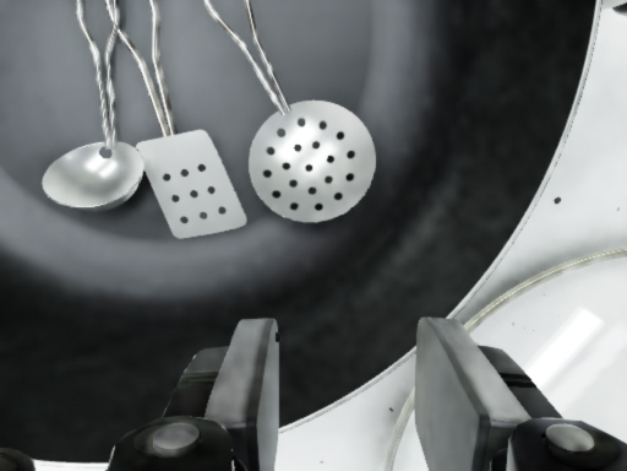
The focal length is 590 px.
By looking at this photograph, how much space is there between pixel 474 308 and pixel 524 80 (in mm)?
122

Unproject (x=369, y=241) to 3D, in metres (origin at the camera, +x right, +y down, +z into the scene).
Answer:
(0.022, 0.002, 0.233)

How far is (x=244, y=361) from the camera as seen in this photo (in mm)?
84

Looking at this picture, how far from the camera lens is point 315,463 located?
0.28m

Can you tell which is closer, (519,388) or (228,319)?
(519,388)

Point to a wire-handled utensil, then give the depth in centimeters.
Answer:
[360, 182], 22.9 centimeters

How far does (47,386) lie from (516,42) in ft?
0.58

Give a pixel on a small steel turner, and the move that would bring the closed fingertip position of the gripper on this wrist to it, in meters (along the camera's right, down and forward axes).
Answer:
(187,157), offset (-0.056, -0.055, 0.129)

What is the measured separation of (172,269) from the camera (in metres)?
0.25

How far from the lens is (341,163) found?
23.6 centimetres

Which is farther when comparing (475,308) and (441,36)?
(475,308)

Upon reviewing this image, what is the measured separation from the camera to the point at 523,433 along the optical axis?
0.205 ft

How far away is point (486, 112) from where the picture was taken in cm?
18.9

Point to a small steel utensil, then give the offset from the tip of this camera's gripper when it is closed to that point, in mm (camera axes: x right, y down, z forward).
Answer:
(109, 177), offset (-88, -48, 131)

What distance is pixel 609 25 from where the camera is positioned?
23.7 centimetres

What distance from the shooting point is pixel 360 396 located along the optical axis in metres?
0.27

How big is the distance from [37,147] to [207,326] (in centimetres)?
9.9

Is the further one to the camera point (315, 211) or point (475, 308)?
point (475, 308)

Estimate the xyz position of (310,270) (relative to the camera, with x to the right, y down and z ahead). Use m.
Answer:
(-0.001, 0.014, 0.241)

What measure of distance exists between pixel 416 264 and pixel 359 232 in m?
0.06
